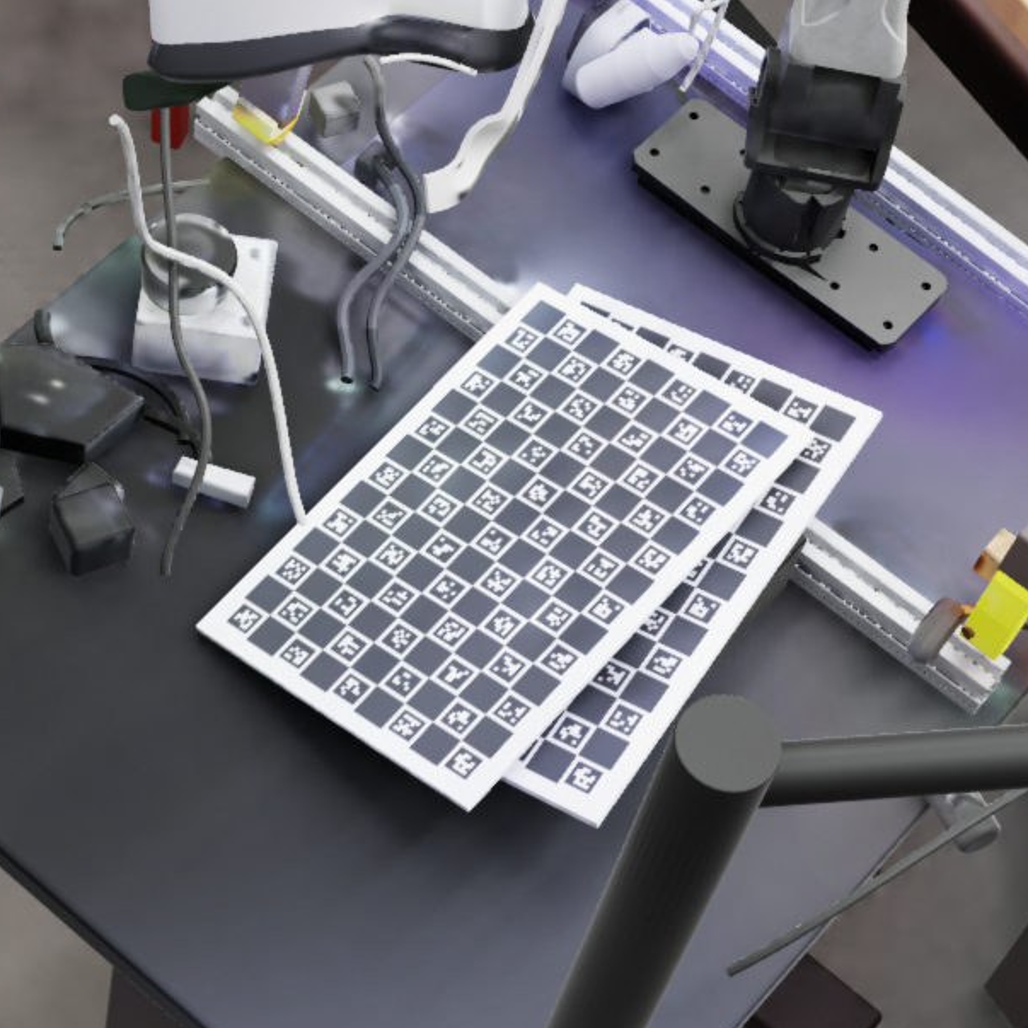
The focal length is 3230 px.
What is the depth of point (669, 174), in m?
1.98
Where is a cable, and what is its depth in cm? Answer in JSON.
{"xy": [345, 317], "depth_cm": 191.9}
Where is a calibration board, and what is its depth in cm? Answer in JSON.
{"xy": [670, 456], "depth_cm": 181.8}
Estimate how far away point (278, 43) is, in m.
1.53
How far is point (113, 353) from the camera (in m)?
1.90
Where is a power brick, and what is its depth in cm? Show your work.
Pixel: (87, 416)
Edges: (48, 458), (71, 355)
Size in pixels = sqrt((71 - 48)^2 + (458 - 355)^2) = 106 px
Real size: about 6.3 cm
Distance = focal length * real size / size in pixels = 3230 * 6.3 / 106 = 192.0 cm
